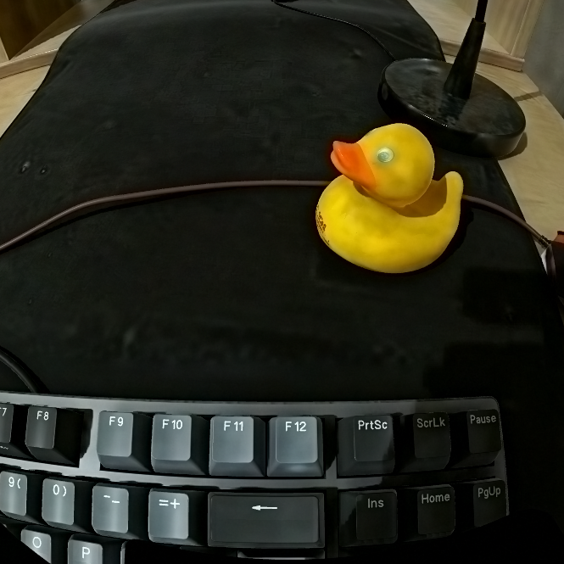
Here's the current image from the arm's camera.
Q1. Which one is deeper in the image, the reddish-brown mouse cable located at column 13, row 241 or the black lamp located at column 450, row 124?
(A) the black lamp
(B) the reddish-brown mouse cable
A1. A

Q2. Find the distance between the yellow rubber duck located at column 415, row 209 and the camera.
(A) 0.189 meters
(B) 0.076 meters
(C) 0.120 meters
(D) 0.048 meters
A2. A

Q3. What's the distance to the surface at column 192, row 313 from the camera position?
(A) 0.117 meters
(B) 0.182 meters
A3. B

Q4. Please determine how far apart the black cable located at column 11, row 360 and the surface at column 192, row 313 are.
(A) 0.446 meters
(B) 0.093 meters
(C) 0.043 meters
(D) 0.204 meters
A4. B

